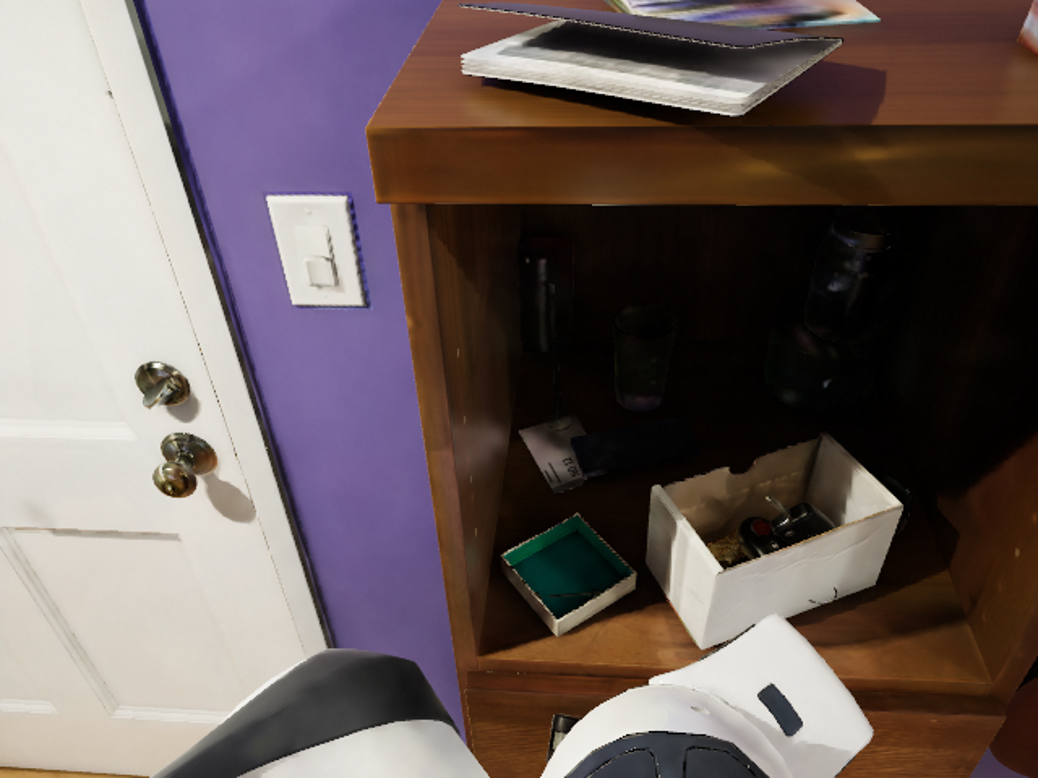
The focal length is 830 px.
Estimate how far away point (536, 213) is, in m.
0.766
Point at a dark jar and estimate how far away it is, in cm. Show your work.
Location: (860, 307)
Edge pixels: (814, 263), (898, 284)
Apparent span = √((898 - 814)² + (284 - 263)²) = 87 px
Physical span ≈ 6.9 cm
Depth = focal length · physical span / apparent span = 830 · 6.9 / 87 = 65.8 cm
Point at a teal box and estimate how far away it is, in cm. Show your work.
Location: (581, 569)
Edge pixels: (525, 598), (609, 546)
Apparent span = √((609 - 525)² + (598 - 546)²) = 99 px
Physical span ≈ 7.3 cm
Depth = focal length · physical span / apparent span = 830 · 7.3 / 99 = 61.2 cm
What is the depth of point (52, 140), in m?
0.782
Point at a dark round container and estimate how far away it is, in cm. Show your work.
Location: (814, 384)
Edge pixels: (768, 343), (872, 385)
Apparent span = √((872 - 768)² + (385 - 343)²) = 112 px
Physical span ≈ 9.6 cm
Depth = focal length · physical span / apparent span = 830 · 9.6 / 112 = 71.1 cm
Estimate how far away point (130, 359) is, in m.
0.946
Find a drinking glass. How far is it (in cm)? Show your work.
Location: (631, 337)
Edge pixels: (644, 303), (644, 411)
Apparent span = 411 - 303 = 108 px
Physical span ≈ 9.7 cm
Depth = focal length · physical span / apparent span = 830 · 9.7 / 108 = 74.5 cm
